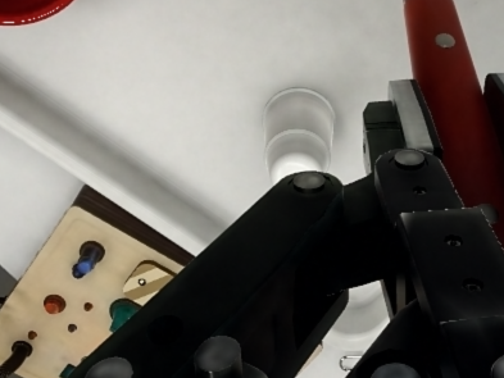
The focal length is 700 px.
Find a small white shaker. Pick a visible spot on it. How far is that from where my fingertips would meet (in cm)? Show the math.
Where the fingertips would meet: pixel (449, 115), depth ≈ 16.9 cm
Small white shaker: pixel (293, 122), depth ≈ 38.7 cm
Ahead = object depth - fingertip depth = 38.7 - 16.9 = 21.8 cm
Right of the fingertips ≈ -4.3 cm
Down from the fingertips ≈ 0.7 cm
Straight-line distance = √(ahead² + right² + down²) = √(21.8² + (-4.3)² + 0.7²) = 22.2 cm
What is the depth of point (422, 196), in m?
0.113
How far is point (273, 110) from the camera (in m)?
0.410
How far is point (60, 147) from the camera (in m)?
0.413
